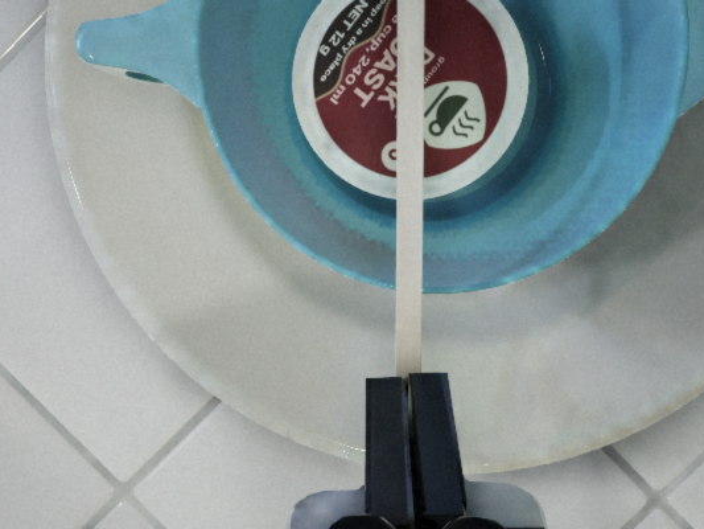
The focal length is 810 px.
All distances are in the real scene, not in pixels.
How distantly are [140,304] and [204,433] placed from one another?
4.9cm

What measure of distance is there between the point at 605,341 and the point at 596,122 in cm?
6.1

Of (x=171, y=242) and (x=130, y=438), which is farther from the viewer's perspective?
(x=130, y=438)

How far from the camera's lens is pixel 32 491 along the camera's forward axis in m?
0.242

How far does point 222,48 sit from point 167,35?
1.3 cm

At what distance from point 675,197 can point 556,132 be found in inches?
1.52

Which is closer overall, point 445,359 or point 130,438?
point 445,359

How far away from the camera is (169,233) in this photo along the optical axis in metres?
0.214

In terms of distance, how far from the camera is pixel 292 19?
201mm

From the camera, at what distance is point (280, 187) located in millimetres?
177

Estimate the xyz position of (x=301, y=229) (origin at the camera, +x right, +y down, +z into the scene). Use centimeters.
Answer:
(-1.0, -0.7, 16.7)

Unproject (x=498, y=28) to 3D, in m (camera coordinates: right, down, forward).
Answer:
(0.031, -0.049, 0.168)

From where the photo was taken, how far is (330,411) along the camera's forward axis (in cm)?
21.2

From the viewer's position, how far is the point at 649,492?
0.769ft

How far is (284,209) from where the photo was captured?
0.169m

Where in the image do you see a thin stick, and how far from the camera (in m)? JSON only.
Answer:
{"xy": [407, 353], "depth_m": 0.150}

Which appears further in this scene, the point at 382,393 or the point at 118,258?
the point at 118,258

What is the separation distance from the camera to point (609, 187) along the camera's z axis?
0.542 ft
